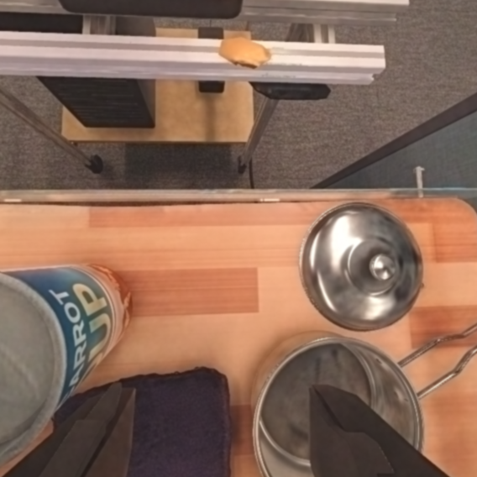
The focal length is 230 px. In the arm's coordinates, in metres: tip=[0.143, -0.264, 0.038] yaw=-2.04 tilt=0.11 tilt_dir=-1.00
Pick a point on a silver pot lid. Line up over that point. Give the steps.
Silver pot lid: pixel (342, 263)
Spot straight below the gripper: (211, 324)
Gap right in the picture ≈ 0.086 m
Gap up in the picture ≈ 0.041 m
Picture right, in the arm's axes = (cos(yaw), sin(yaw)) = (cos(-2.04), sin(-2.04)) = (-0.452, -0.892)
Picture up, in the arm's axes = (-sin(yaw), cos(yaw)) = (0.892, -0.452)
Move = gap right × picture right + gap up × picture up = 0.086 × (-0.452, -0.892) + 0.041 × (0.892, -0.452) = (-0.002, -0.095) m
Target = tip + move = (0.143, -0.264) + (-0.002, -0.095) = (0.141, -0.359) m
Distance to move = √((-0.002)² + (-0.095)²) = 0.095 m
Lined up already (within 0.02 m)? 0.095 ≥ 0.02, so no
